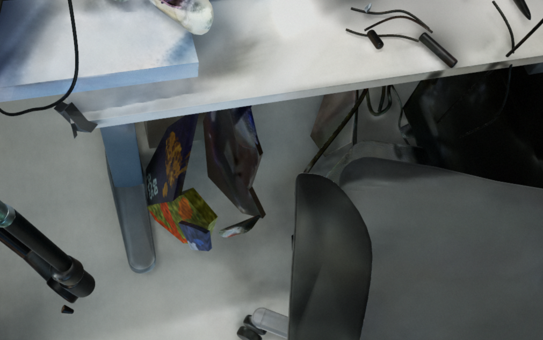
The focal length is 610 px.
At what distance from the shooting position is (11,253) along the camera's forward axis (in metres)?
1.437

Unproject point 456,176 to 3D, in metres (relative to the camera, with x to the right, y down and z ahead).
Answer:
(0.333, 0.011, 1.097)

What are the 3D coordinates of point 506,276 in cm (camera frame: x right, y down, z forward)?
(40.1, 18.1, 103.9)

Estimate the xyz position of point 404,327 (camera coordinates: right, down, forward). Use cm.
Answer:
(21.5, 25.3, 98.0)

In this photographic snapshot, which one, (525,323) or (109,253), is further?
(109,253)

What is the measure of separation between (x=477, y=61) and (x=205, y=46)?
359mm

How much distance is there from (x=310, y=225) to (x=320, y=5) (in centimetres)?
29.5

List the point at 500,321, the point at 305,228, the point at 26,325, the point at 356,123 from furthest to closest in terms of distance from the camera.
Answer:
the point at 356,123
the point at 26,325
the point at 500,321
the point at 305,228

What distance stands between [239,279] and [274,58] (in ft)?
2.725

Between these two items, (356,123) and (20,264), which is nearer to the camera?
(20,264)

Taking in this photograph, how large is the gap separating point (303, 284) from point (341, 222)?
0.304 ft

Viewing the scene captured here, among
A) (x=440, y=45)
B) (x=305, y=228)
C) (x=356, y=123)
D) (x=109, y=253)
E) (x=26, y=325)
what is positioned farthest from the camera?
(x=356, y=123)

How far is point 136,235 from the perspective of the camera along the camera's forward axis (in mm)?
1460

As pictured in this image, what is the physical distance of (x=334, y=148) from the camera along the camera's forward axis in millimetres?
1664

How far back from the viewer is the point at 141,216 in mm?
1479

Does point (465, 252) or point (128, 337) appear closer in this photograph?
point (465, 252)

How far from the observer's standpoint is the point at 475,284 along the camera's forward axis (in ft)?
3.364

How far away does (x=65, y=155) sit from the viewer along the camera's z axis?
5.100 feet

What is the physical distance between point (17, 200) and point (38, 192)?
0.052m

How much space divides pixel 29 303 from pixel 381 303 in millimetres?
846

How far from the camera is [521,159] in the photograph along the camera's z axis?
1.243 m

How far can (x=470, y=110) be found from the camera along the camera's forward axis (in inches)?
55.08

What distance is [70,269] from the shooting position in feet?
1.798
